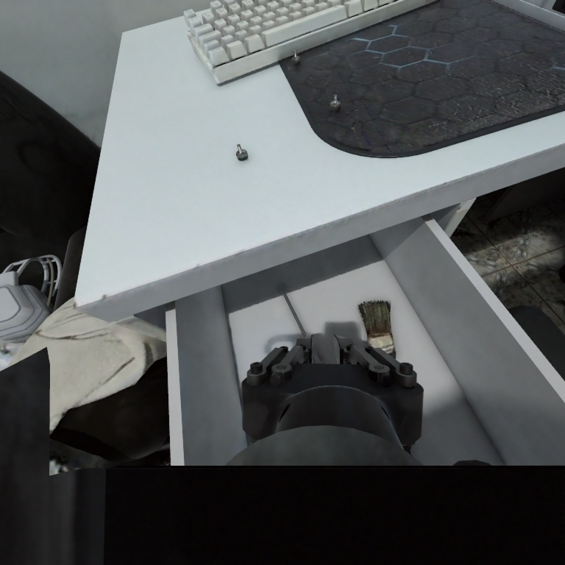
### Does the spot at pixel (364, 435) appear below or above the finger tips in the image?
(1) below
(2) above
1

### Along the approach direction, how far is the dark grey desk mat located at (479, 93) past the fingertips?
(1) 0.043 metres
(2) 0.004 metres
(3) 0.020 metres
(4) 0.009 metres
3

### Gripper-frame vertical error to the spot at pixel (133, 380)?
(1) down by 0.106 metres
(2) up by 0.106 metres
1

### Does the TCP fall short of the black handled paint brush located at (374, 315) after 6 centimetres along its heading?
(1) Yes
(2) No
1

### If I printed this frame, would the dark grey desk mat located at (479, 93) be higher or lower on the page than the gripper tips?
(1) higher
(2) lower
1

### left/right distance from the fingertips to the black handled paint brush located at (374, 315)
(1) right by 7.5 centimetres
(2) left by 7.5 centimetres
1

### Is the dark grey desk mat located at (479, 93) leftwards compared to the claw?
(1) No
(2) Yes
1

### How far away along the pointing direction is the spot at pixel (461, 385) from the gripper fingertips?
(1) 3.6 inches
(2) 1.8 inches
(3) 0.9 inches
2

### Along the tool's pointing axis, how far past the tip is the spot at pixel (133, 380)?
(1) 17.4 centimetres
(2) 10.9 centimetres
2

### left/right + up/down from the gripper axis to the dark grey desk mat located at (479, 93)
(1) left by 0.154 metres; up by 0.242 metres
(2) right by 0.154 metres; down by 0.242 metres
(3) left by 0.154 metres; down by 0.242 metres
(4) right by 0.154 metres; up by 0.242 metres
4

